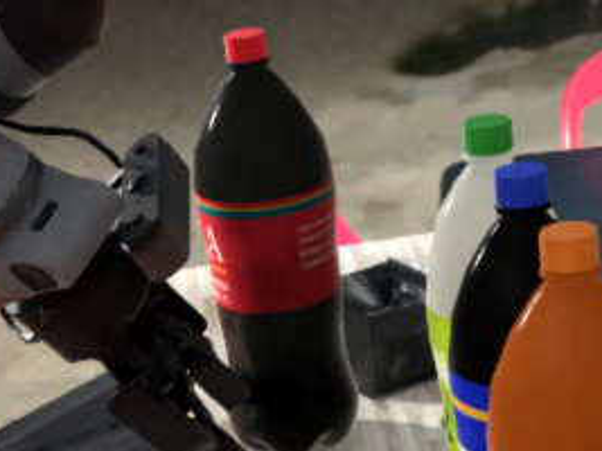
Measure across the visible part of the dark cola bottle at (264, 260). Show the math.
Physical span ≈ 9.8 cm
Opposite edges: (210, 267), (338, 251)
Apparent span = √((338 - 210)² + (267 - 251)²) = 129 px
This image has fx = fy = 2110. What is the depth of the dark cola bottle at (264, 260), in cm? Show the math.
Depth = focal length · physical span / apparent span = 2110 · 9.8 / 129 = 160.3 cm
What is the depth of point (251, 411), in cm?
163.9
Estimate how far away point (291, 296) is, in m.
1.591
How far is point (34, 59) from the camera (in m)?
1.243
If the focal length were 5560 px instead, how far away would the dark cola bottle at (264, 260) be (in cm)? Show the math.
Depth = focal length · physical span / apparent span = 5560 · 9.8 / 129 = 422.4 cm
